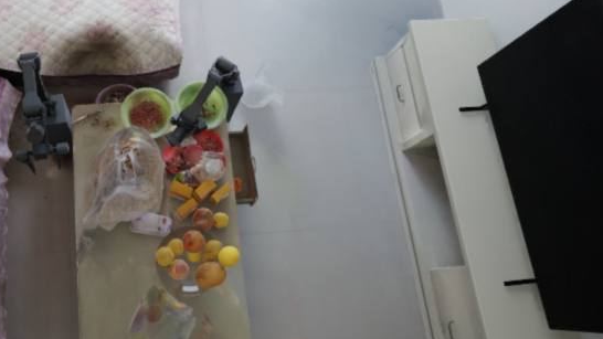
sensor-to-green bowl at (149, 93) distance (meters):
2.23
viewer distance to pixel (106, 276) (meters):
2.05
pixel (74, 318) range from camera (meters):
2.38
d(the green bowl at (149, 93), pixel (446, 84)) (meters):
1.49
